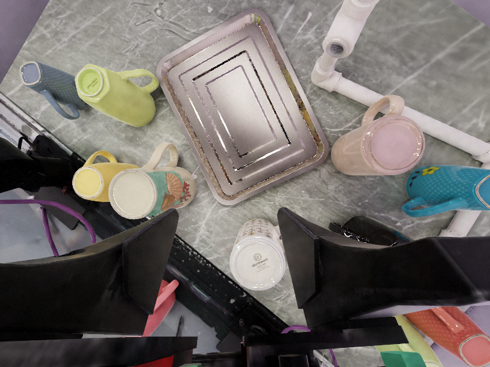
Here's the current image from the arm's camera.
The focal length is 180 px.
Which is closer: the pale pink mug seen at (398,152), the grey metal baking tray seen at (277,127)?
the pale pink mug

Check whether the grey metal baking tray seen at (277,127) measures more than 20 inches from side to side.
no

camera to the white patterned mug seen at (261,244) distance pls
10.7 inches

